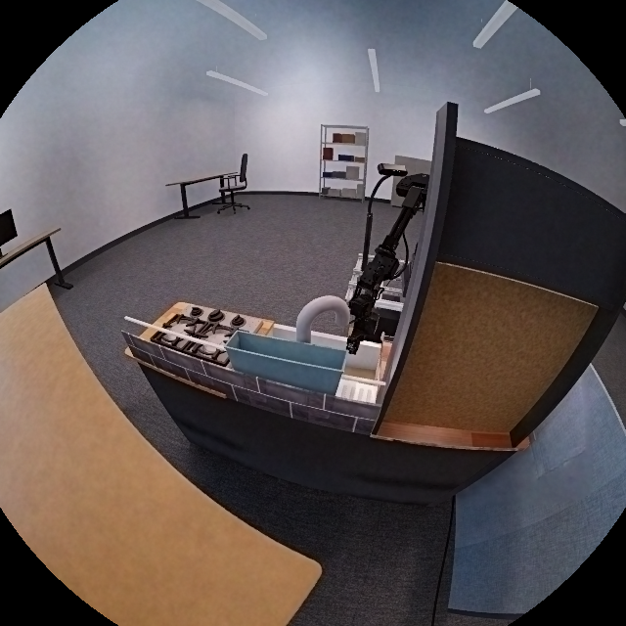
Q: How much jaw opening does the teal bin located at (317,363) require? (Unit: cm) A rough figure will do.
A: About 8 centimetres.
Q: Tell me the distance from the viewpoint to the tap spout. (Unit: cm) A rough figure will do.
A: About 42 centimetres.
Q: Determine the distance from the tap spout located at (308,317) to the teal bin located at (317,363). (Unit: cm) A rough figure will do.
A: About 9 centimetres.
